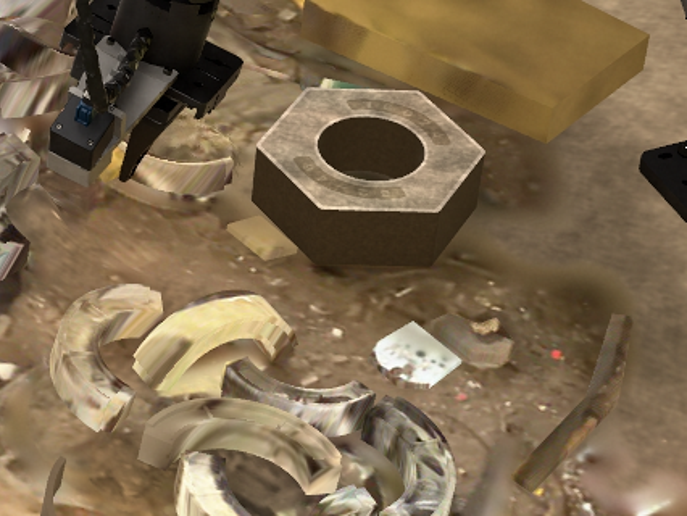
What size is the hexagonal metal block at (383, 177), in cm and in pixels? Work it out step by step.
Physical size ≈ 14.7 cm
Edges: (253, 173), (480, 181)
Size in the image = sqrt((480 - 253)^2 + (181 - 173)^2) = 227 px
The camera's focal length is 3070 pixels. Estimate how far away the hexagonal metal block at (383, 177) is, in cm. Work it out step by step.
Depth = focal length * physical size / size in the image = 3070 * 14.7 / 227 = 198.8 cm
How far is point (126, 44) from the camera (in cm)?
186.2
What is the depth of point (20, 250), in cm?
185.5
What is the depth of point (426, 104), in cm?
202.6
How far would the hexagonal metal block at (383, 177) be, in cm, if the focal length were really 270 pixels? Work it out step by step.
Depth = focal length * physical size / size in the image = 270 * 14.7 / 227 = 17.5 cm
